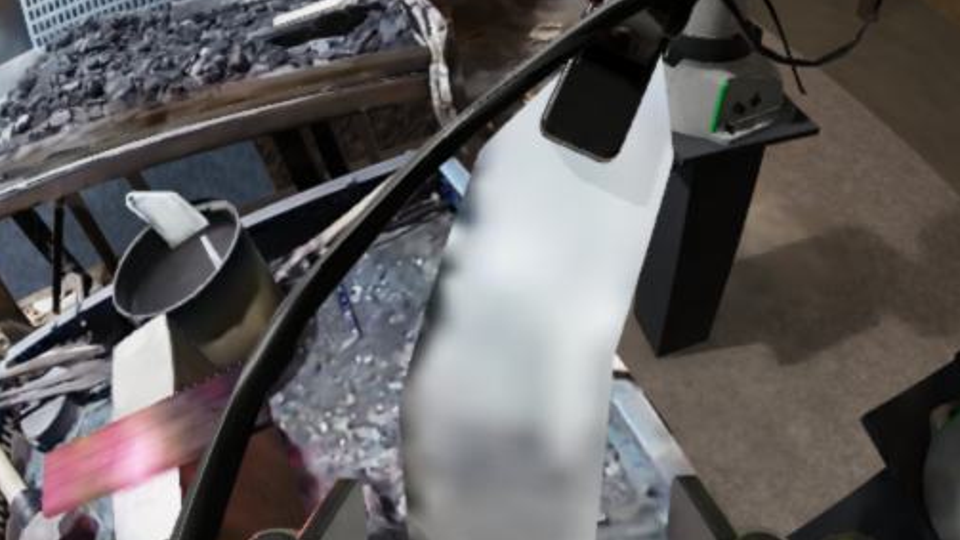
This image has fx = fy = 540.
Operator: What's the camera depth reading for the flat pink bar at (x=130, y=458)?
Robot: 33.8 cm
Operator: What's the camera depth reading for the point at (x=922, y=493)?
Robot: 35.1 cm
Operator: I need to line up with the flat pink bar at (x=130, y=458). How far sideways?
Robot: Left by 30.9 cm
Operator: How much up-down offset separates the flat pink bar at (x=130, y=458) from the TCP's approach line in the tool frame?
Robot: Down by 9.5 cm
Operator: From the jaws, how far left or right is the point at (x=922, y=493)?
Robot: Right by 35.4 cm
Operator: How much up-down offset separates the point at (x=922, y=493) from the TCP's approach line in the tool frame?
Robot: Down by 13.8 cm
